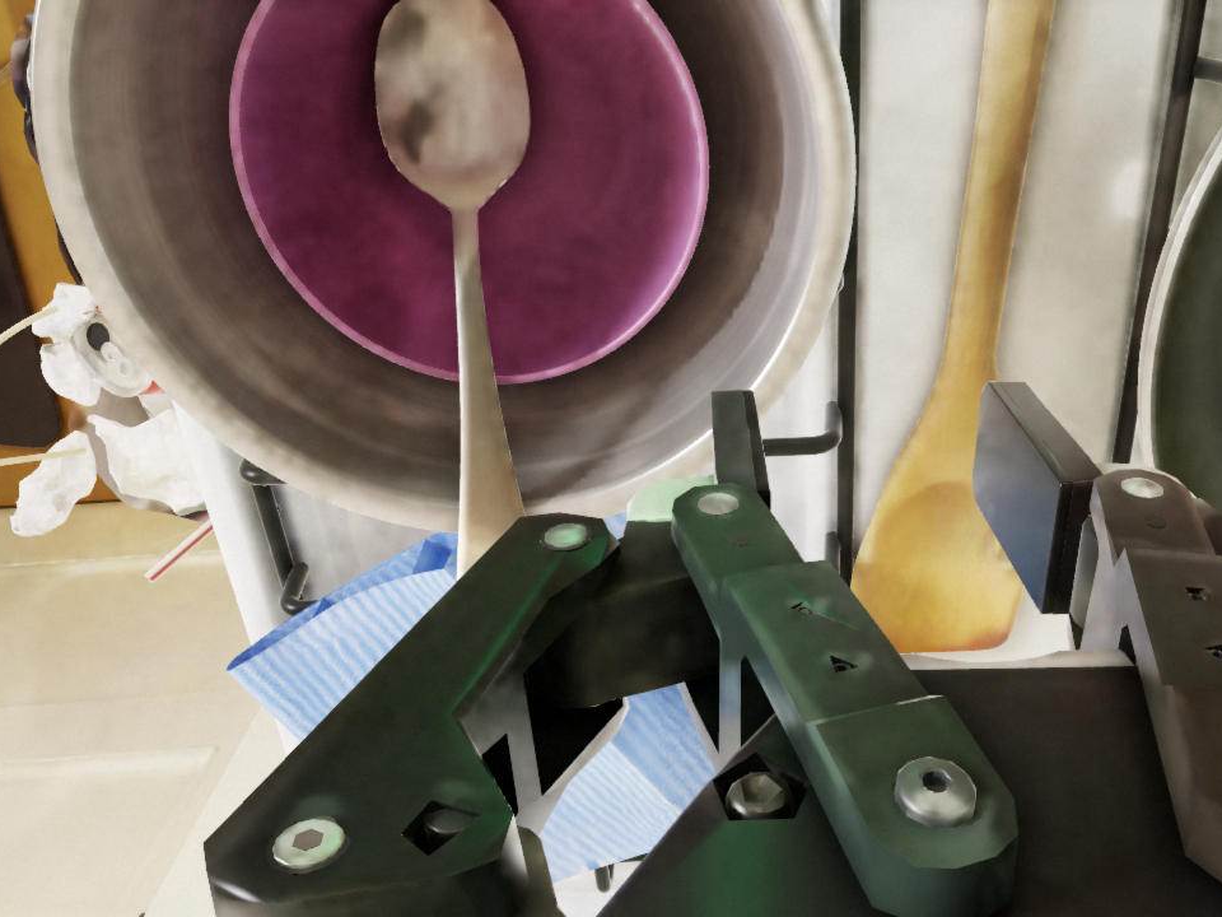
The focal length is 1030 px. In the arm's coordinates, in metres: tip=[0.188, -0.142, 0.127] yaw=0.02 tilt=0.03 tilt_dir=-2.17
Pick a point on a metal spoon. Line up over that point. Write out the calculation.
Metal spoon: at (462, 159)
Spot straight below the gripper: (812, 293)
Gap right in the image ≈ -0.092 m
Gap up in the image ≈ 0.020 m
Image right, in the arm's axes = (cos(yaw), sin(yaw)) = (cos(0.02), sin(0.02)) = (1.000, 0.020)
Image up, in the arm's axes = (-sin(yaw), cos(yaw)) = (-0.020, 1.000)
Move = gap right × image right + gap up × image up = -0.092 × (1.000, 0.020) + 0.020 × (-0.020, 1.000) = (-0.092, 0.018) m
Target = tip + move = (0.188, -0.142) + (-0.092, 0.018) = (0.096, -0.124) m
Distance to move = √((-0.092)² + 0.018²) = 0.094 m
Lined up before the move (within 0.02 m)? 0.094 ≥ 0.02, so no
